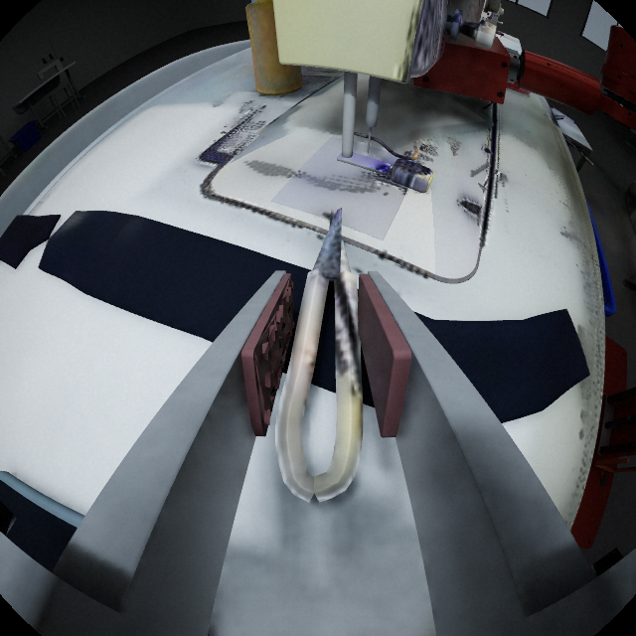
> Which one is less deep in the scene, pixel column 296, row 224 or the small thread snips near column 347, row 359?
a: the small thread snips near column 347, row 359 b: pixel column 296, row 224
a: the small thread snips near column 347, row 359
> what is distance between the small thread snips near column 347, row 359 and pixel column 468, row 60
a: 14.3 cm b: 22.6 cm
b: 22.6 cm
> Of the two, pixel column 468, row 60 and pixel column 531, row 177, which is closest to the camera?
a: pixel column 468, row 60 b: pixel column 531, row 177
a: pixel column 468, row 60
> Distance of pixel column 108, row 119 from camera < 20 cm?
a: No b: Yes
a: No
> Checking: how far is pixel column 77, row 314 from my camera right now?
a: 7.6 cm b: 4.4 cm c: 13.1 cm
c: 13.1 cm
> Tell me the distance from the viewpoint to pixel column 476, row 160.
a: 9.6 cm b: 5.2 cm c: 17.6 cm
c: 17.6 cm
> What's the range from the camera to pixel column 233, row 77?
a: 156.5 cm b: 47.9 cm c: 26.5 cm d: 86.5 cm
c: 26.5 cm
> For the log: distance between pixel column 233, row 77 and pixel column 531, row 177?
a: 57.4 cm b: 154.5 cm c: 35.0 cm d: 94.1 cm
c: 35.0 cm
